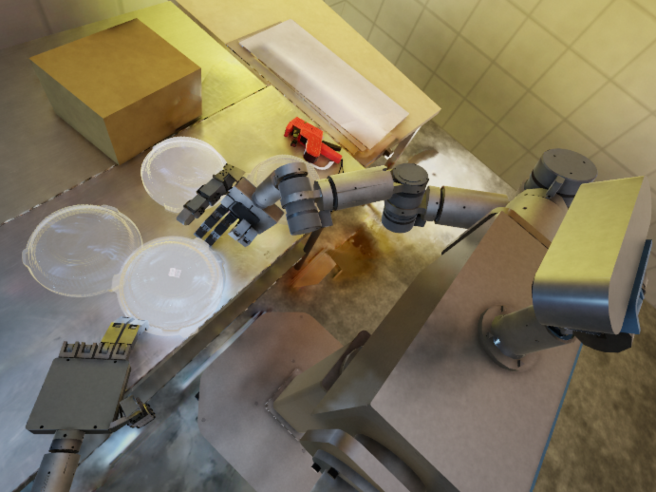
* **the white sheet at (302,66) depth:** 1.45 m
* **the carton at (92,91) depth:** 0.88 m
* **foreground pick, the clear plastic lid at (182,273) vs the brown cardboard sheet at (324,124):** The clear plastic lid
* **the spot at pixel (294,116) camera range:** 1.30 m
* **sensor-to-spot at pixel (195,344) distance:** 1.43 m
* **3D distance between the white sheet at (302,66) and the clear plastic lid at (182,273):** 1.04 m
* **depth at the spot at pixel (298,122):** 1.23 m
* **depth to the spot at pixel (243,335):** 1.31 m
